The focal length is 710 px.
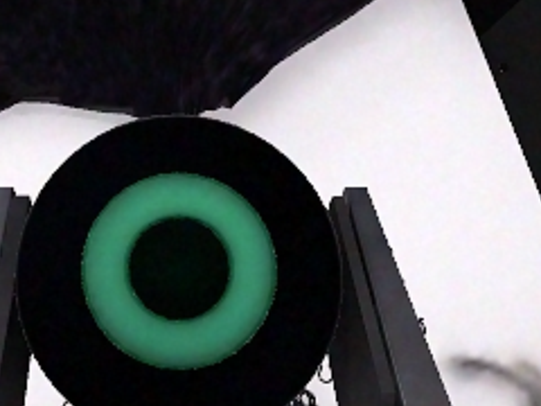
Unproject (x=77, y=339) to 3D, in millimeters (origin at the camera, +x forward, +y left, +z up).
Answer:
(106, 29, -21)

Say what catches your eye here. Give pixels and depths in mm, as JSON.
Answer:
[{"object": "black thread cone", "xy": [116, 265], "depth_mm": 106}]

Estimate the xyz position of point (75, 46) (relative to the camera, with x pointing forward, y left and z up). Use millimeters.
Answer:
(290, 83, 67)

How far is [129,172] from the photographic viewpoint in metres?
0.112

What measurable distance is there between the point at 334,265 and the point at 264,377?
0.068 ft

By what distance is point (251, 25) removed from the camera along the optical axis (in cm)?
28.5

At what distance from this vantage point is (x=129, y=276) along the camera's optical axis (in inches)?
4.26

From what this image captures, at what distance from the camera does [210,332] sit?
0.350ft

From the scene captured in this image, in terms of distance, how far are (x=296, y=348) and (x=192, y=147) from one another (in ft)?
0.116

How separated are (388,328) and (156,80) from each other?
198mm

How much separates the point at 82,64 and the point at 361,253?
20.6cm

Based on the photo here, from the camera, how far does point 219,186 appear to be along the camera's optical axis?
11.1 cm

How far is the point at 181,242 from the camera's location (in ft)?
0.360

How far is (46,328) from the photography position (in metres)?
0.106

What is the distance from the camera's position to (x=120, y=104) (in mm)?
298
